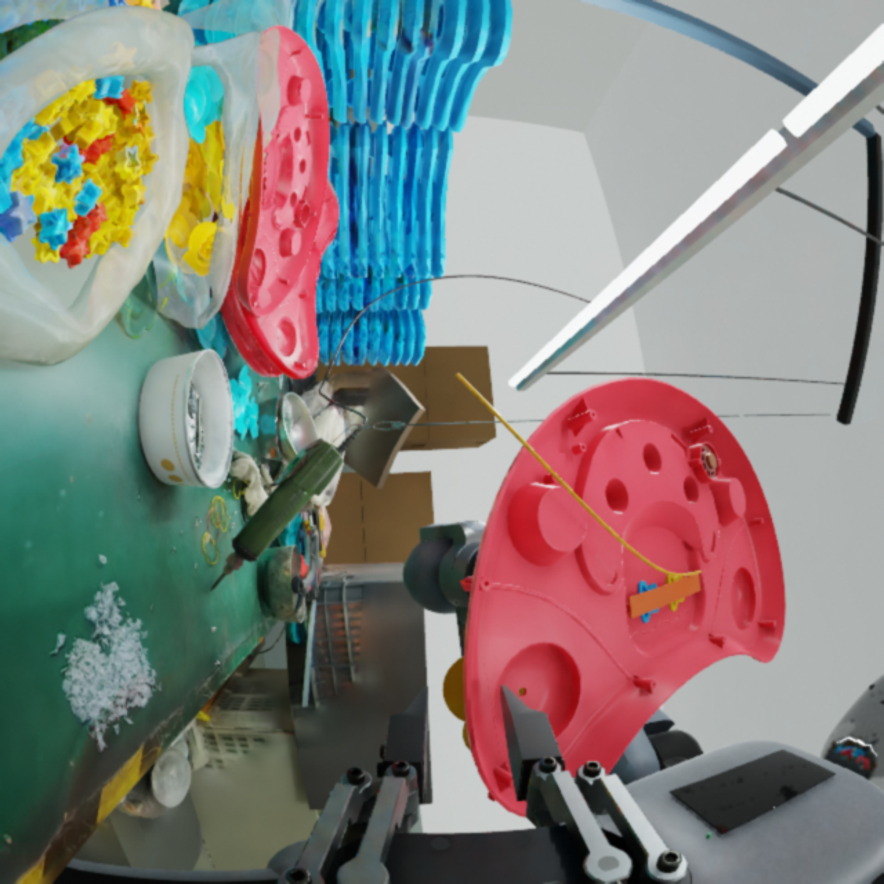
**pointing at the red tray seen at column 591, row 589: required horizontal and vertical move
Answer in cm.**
right 7.2, then up 2.5

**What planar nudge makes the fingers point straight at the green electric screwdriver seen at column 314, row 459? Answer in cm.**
left 16.7, then up 7.8

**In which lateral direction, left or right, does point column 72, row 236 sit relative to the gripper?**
left

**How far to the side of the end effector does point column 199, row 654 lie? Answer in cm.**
left 29.0

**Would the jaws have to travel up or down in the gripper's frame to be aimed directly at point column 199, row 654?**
down

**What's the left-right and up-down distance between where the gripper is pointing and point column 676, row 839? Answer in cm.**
right 15.0, then down 16.5

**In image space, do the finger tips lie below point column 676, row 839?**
no

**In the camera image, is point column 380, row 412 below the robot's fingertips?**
no

